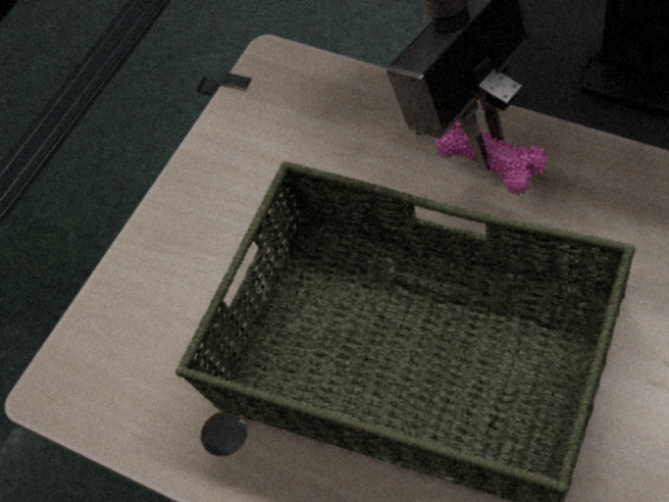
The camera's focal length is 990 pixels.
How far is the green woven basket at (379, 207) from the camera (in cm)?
99.0
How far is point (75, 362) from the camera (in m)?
1.111
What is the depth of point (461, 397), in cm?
102.1
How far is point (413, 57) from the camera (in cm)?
93.8
